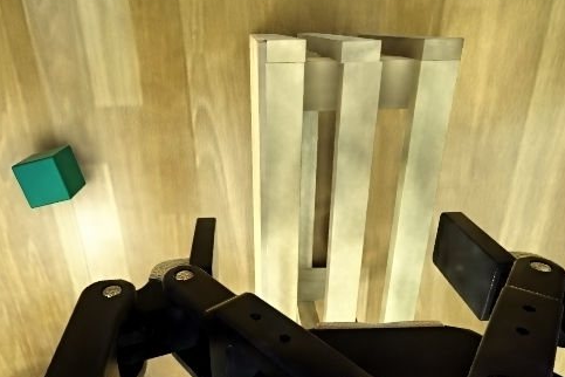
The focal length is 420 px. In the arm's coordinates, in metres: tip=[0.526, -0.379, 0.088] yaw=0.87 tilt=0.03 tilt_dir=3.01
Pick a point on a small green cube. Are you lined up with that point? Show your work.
Small green cube: pixel (48, 168)
Going straight down, the gripper lands at: (297, 163)
Error right in the picture ~ -0.137 m
Error up in the picture ~ 0.006 m
Picture right, in the arm's axes = (cos(yaw), sin(yaw)) = (cos(0.87), sin(0.87)) = (0.645, 0.764)
Picture up, in the arm's axes = (-sin(yaw), cos(yaw)) = (-0.764, 0.645)
Move = error right * picture right + error up * picture up = -0.137 * (0.645, 0.764) + 0.006 * (-0.764, 0.645) = (-0.093, -0.101) m
Goal = tip + move = (0.526, -0.379) + (-0.093, -0.101) = (0.433, -0.480) m
Distance to move = sqrt((-0.093)**2 + (-0.101)**2) = 0.137 m
Lined up (within 0.02 m)? 0.137 >= 0.02, so no
